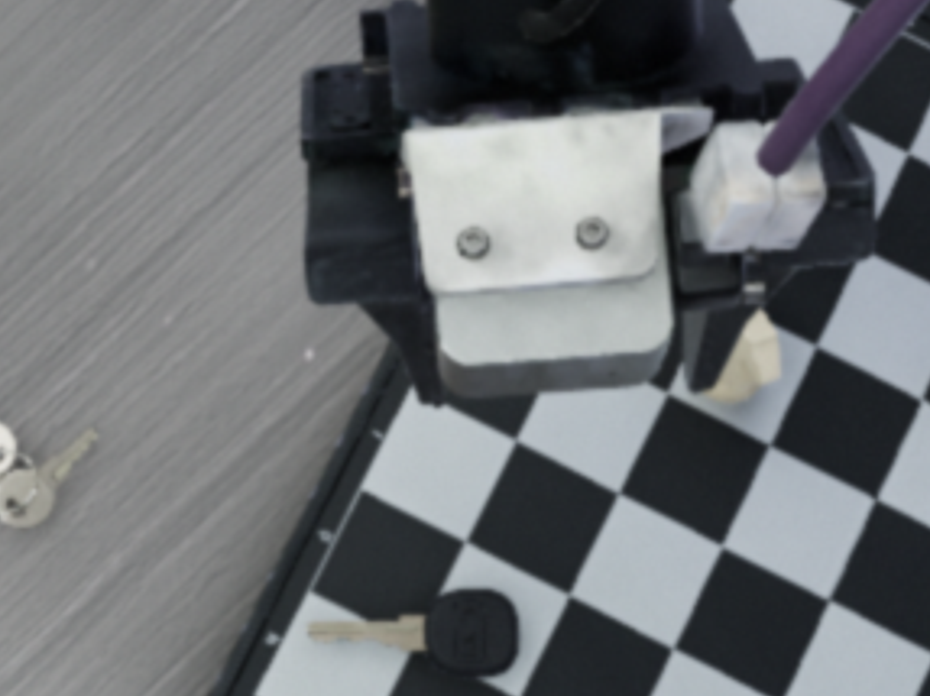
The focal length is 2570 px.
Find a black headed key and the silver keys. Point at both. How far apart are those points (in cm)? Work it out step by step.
Black headed key: pixel (471, 623), depth ~ 76.6 cm
Silver keys: pixel (34, 493), depth ~ 78.4 cm
Offset across the image ~ 13.7 cm
Depth offset = 78.4 - 76.6 = 1.8 cm
Total distance = sqrt(offset across the image**2 + depth offset**2) = sqrt(13.7**2 + 1.8**2) = 13.8 cm
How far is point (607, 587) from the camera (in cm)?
77.6
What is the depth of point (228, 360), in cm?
80.3
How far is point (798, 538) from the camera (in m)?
0.783
